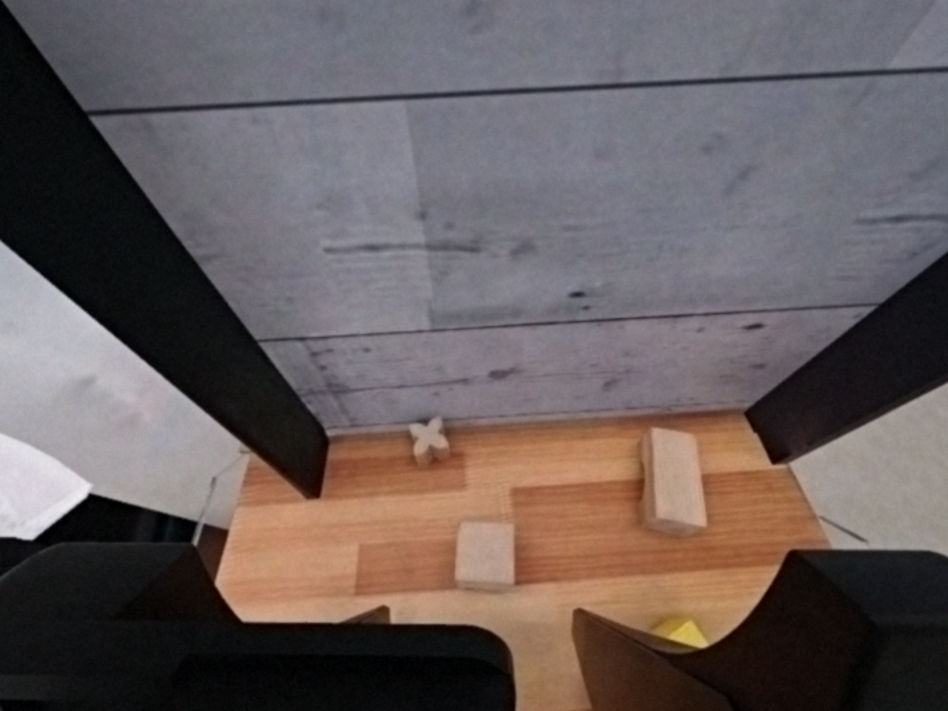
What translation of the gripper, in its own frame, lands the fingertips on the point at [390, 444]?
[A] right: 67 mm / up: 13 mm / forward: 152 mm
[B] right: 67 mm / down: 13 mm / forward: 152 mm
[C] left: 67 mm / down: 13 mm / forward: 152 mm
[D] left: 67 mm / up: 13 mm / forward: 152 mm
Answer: C
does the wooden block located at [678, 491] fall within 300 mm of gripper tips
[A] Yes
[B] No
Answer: A
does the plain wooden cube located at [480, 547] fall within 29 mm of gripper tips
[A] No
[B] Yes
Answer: A
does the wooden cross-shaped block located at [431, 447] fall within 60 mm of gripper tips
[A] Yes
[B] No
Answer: B
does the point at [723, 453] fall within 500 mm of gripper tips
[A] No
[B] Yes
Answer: B
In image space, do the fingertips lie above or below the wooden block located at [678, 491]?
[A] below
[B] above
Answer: A
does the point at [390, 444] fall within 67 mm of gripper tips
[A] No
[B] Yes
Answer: A
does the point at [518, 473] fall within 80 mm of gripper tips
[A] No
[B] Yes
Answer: A
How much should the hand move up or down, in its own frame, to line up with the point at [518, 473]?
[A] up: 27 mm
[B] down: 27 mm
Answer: B
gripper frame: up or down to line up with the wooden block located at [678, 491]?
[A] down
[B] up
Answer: A
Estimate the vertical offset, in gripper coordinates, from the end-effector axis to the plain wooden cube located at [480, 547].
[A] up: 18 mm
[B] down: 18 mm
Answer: B
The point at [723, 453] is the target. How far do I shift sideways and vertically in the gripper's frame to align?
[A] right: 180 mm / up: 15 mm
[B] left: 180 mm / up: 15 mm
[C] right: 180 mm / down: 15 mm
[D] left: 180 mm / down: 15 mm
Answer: C
